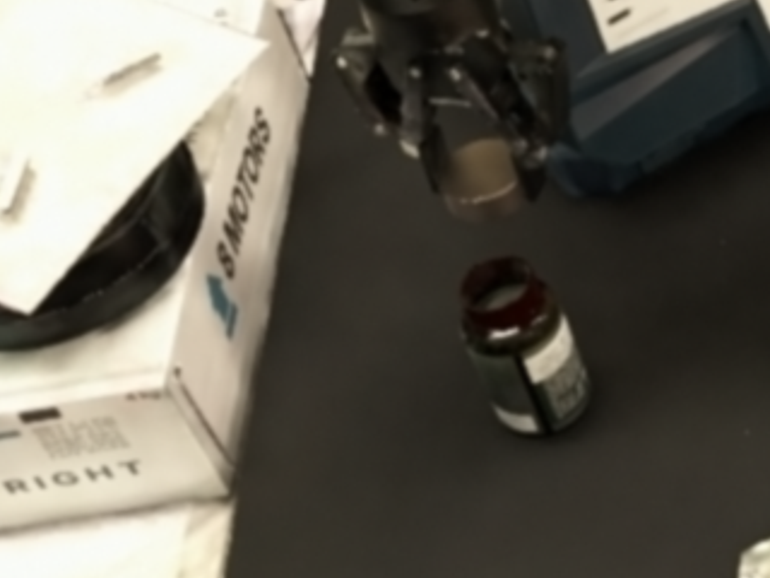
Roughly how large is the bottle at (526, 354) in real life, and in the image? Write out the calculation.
Actual span ≈ 12.2 cm
Opposite edges: (484, 260), (561, 433)
Apparent span = √((561 − 484)² + (433 − 260)²) = 189 px
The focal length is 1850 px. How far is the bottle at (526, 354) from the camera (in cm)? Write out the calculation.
Distance from the camera = focal length × actual span ÷ apparent span = 1850 × 12.2 ÷ 189 = 119.4 cm
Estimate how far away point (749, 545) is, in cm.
110.4
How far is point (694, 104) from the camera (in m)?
1.241
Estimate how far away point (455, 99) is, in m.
1.056
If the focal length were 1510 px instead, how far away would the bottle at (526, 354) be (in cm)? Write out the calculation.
Distance from the camera = focal length × actual span ÷ apparent span = 1510 × 12.2 ÷ 189 = 97.5 cm
